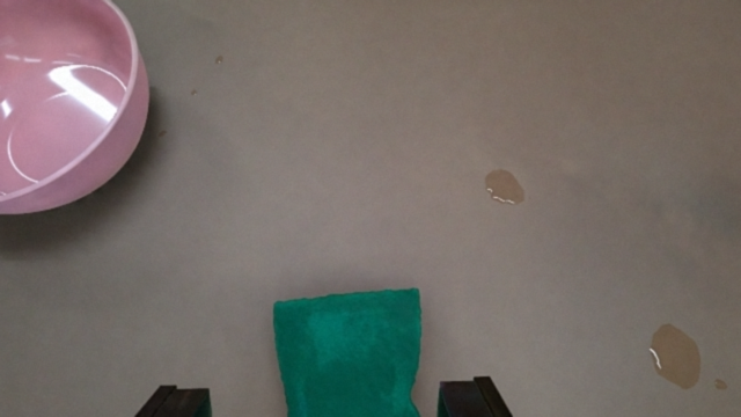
Pointing the fingers straight at point x=152, y=61 calls for a shift of 4.9 in left and 5.5 in up.
To center point x=549, y=414 on the tool axis, the gripper moves 3.9 in right and 1.7 in down.
From the end effector fingertips to point x=63, y=329 it is 7.1 in.
Point x=549, y=414 lies at roughly 9.6 in from the camera.
